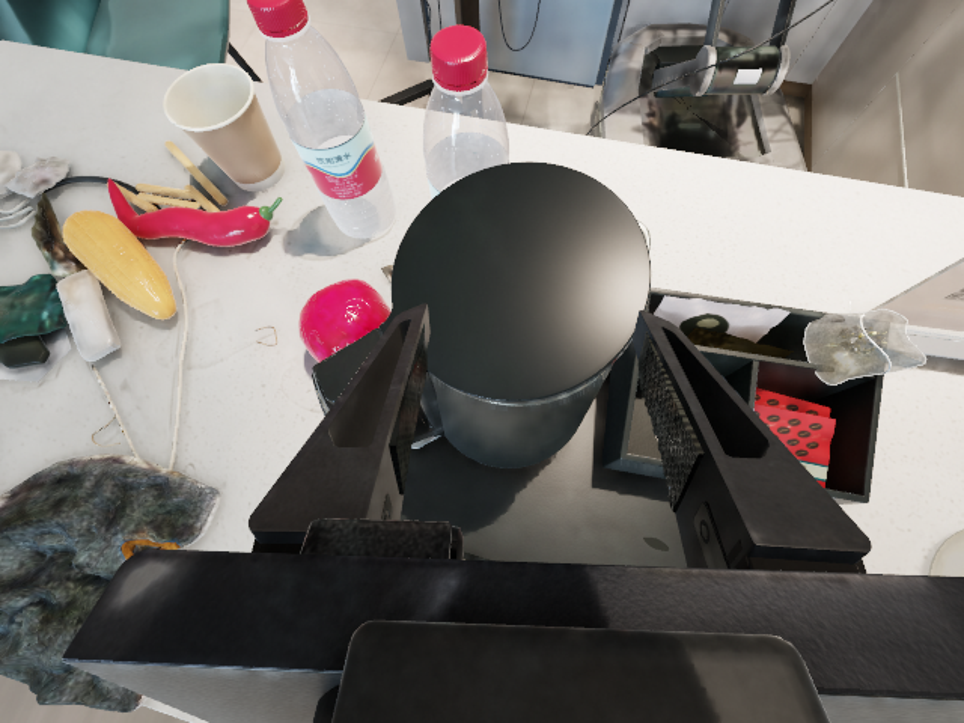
Quick check: width of the tan cup @ column 214, row 97? A rough figure will do. Tell me briefly.
Just about 3 inches.
Figure out the length of the yellow toy corn cob. A rough figure will do. Tell me briefly.
Probably 5 inches.
Set the gripper width for the yellow toy corn cob: how wide is it? A rough figure will do. Tell me briefly.
About 2 inches.
how long is the thing, the clear bottle @ column 321, row 104
A rough figure will do. Tell me briefly.
Roughly 7 inches at its longest.
